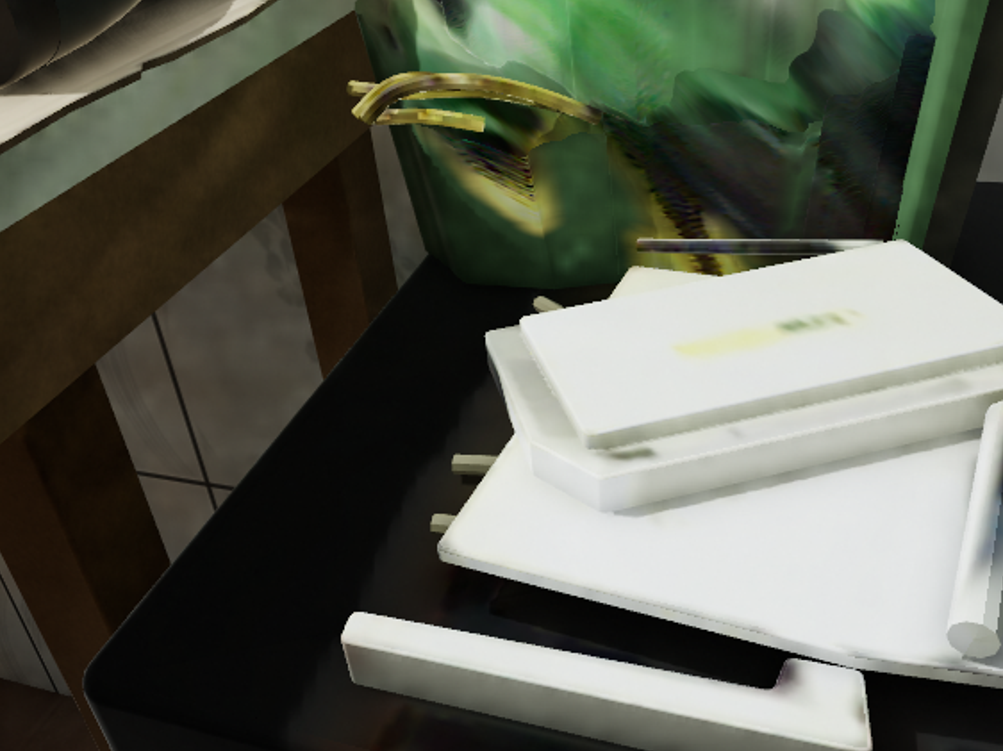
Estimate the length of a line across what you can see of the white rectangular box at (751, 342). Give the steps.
Actual size ≈ 15.5 cm
Edges: (549, 384), (986, 294)
Apparent size = √((986 − 549)² + (384 − 294)²) = 446 px
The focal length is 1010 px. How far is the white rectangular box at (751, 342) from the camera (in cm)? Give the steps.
Depth = focal length × actual size ÷ apparent size = 1010 × 15.5 ÷ 446 = 35.1 cm
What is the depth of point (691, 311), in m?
0.356
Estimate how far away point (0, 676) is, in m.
1.212
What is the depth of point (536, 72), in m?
0.430
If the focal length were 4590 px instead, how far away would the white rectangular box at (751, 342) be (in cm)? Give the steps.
Depth = focal length × actual size ÷ apparent size = 4590 × 15.5 ÷ 446 = 159.5 cm
